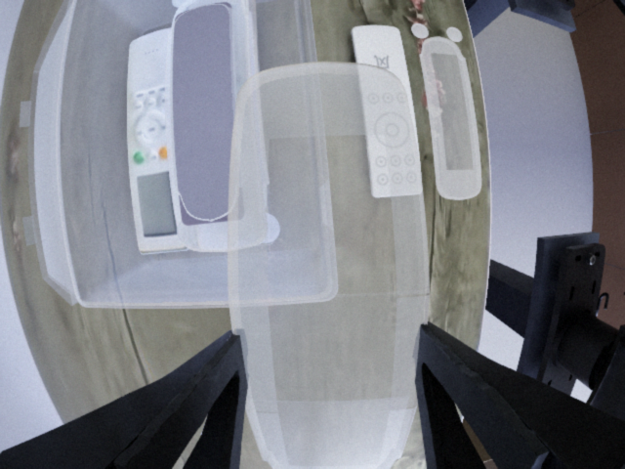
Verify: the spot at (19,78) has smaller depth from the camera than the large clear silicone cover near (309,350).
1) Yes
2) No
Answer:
2
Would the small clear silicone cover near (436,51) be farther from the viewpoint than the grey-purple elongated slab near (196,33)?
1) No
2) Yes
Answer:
2
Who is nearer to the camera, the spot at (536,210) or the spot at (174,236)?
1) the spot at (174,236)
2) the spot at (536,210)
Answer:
1
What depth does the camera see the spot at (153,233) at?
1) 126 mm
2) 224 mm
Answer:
2
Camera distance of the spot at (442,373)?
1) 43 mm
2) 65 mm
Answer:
2
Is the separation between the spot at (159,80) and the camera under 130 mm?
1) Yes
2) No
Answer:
2
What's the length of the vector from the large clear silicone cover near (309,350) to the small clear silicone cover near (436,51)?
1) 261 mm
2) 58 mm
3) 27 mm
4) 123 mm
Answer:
1
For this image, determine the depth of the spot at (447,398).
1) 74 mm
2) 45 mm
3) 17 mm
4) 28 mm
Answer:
1
